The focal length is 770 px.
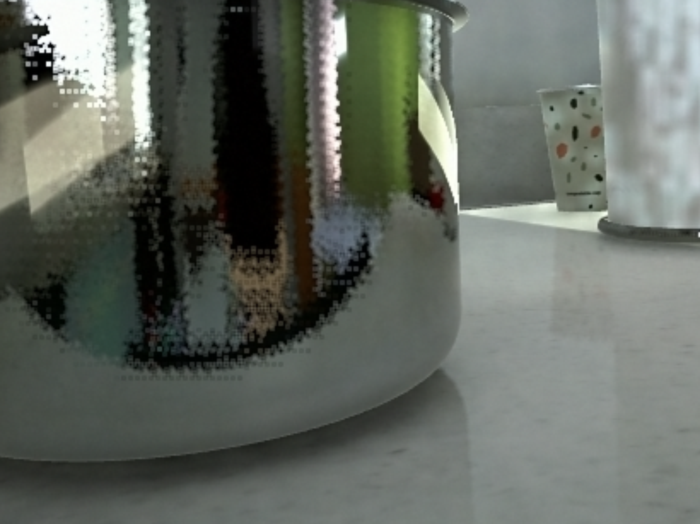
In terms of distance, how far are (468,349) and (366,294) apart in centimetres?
8.6

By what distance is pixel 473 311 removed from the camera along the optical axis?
1.011 feet

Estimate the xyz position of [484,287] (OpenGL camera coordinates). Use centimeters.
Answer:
(6.2, -1.1, -35.6)

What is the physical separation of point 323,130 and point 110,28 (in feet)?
0.156

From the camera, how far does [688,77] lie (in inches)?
16.99

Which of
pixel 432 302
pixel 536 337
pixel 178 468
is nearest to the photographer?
pixel 178 468

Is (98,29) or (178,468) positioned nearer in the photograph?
(98,29)

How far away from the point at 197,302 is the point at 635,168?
1.209ft

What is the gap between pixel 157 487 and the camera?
168mm

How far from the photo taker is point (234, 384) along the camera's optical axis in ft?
0.546

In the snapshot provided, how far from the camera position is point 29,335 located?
16.4cm

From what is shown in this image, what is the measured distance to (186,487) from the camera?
0.167m

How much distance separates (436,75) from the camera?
195mm

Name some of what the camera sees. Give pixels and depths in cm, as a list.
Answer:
- metal pot [45, 127]: 15.5 cm

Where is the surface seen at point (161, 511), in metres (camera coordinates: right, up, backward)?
(-0.036, -0.047, -0.157)

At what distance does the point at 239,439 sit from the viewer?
17.3cm

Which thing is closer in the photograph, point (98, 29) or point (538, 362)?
point (98, 29)

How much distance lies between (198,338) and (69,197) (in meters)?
0.038
